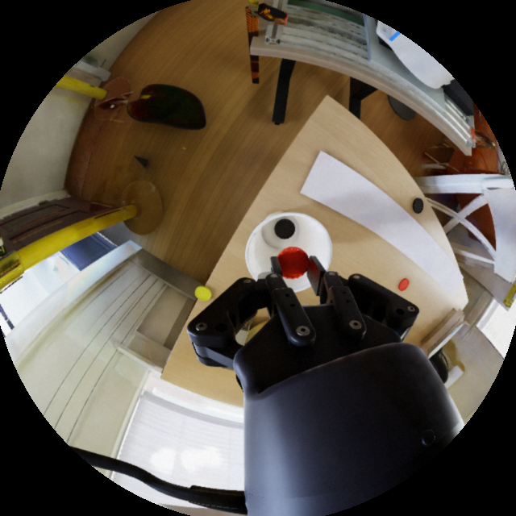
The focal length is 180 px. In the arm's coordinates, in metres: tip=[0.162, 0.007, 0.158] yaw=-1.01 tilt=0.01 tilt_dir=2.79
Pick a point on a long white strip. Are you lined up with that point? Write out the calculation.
Long white strip: at (376, 212)
Where the gripper would land: (279, 232)
Gap right in the picture ≈ 0.175 m
Gap up in the picture ≈ 0.036 m
Picture right, in the arm's axes = (cos(yaw), sin(yaw)) = (cos(-1.01), sin(-1.01)) = (0.532, -0.847)
Picture up, in the arm's axes = (-sin(yaw), cos(yaw)) = (0.847, 0.532)
Move = gap right × picture right + gap up × picture up = 0.175 × (0.532, -0.847) + 0.036 × (0.847, 0.532) = (0.124, -0.129) m
Goal = tip + move = (0.162, 0.007) + (0.124, -0.129) = (0.286, -0.122) m
Length of the move = √(0.124² + (-0.129)²) = 0.179 m
Lined up (within 0.02 m)? 0.179 ≥ 0.02, so no
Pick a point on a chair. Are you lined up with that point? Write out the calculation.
Chair: at (449, 184)
Where the gripper would land: (279, 232)
Gap right in the picture ≈ 0.409 m
Gap up in the picture ≈ 0.128 m
Picture right, in the arm's axes = (cos(yaw), sin(yaw)) = (cos(-1.01), sin(-1.01)) = (0.532, -0.847)
Picture up, in the arm's axes = (-sin(yaw), cos(yaw)) = (0.847, 0.532)
Move = gap right × picture right + gap up × picture up = 0.409 × (0.532, -0.847) + 0.128 × (0.847, 0.532) = (0.326, -0.278) m
Goal = tip + move = (0.162, 0.007) + (0.326, -0.278) = (0.488, -0.271) m
Length of the move = √(0.326² + (-0.278)²) = 0.428 m
Lined up (within 0.02 m)? 0.428 ≥ 0.02, so no
